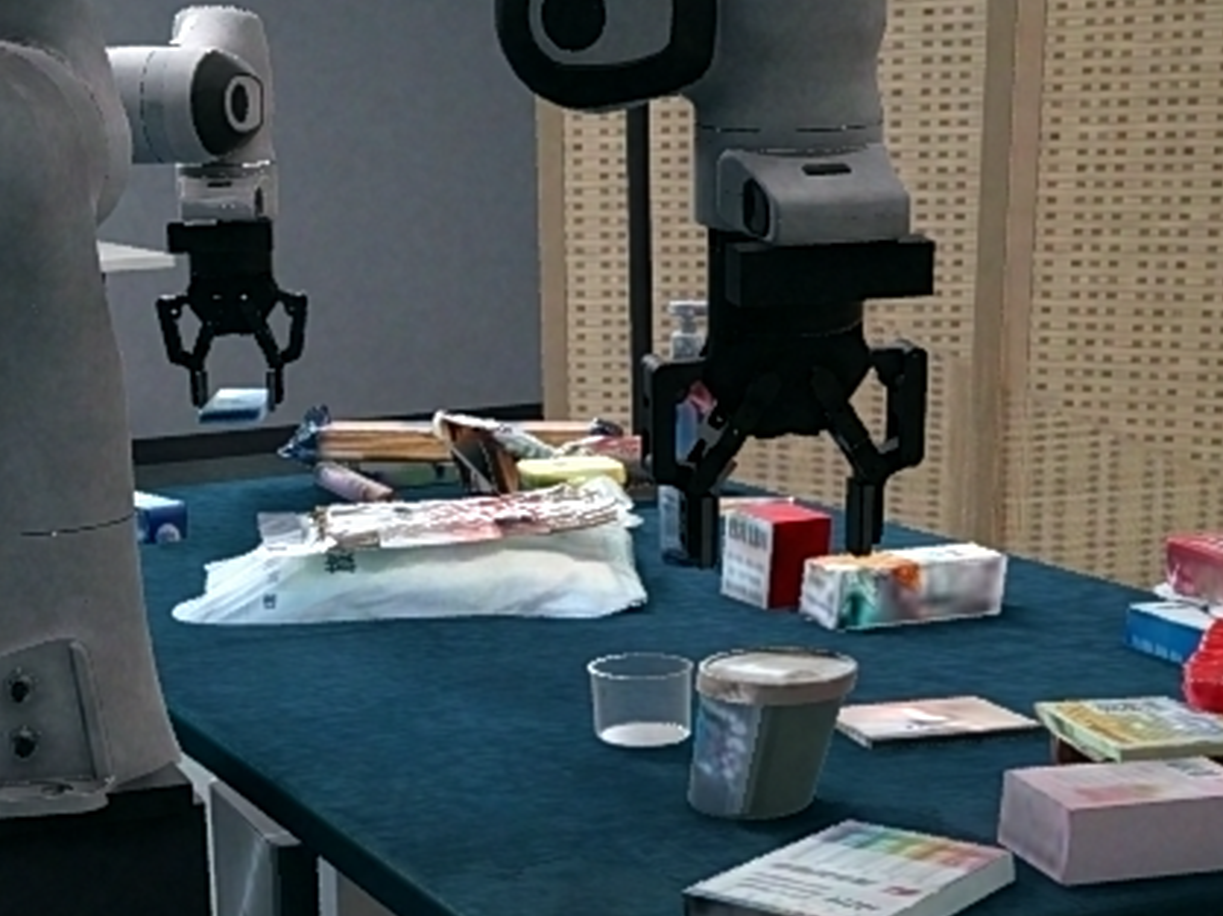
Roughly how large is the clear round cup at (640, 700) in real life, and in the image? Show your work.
True size: about 5.4 cm
Opposite edges: (593, 700), (690, 700)
Size in the image = 690 - 593 = 97 px
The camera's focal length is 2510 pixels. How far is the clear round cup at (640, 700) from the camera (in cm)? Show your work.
Distance from the camera = focal length * true size / size in the image = 2510 * 5.4 / 97 = 139.7 cm
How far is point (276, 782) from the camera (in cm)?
138.7
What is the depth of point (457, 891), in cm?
118.5
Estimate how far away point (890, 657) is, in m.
1.611
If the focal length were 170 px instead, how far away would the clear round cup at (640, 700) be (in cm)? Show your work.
Distance from the camera = focal length * true size / size in the image = 170 * 5.4 / 97 = 9.5 cm
